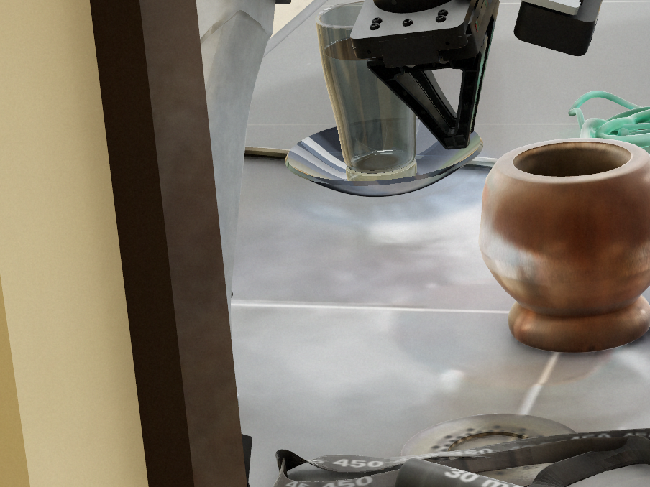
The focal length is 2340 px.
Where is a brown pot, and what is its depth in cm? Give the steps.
Location: (561, 246)
Edge pixels: (564, 138), (564, 352)
Apparent size = 352 - 138 = 214 px
Real size: about 13.8 cm
Depth = focal length * real size / apparent size = 2340 * 13.8 / 214 = 150.9 cm
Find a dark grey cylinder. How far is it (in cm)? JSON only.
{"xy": [425, 486], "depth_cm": 121.7}
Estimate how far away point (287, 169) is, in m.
1.815
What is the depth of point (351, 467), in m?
1.280
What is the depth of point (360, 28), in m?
1.293
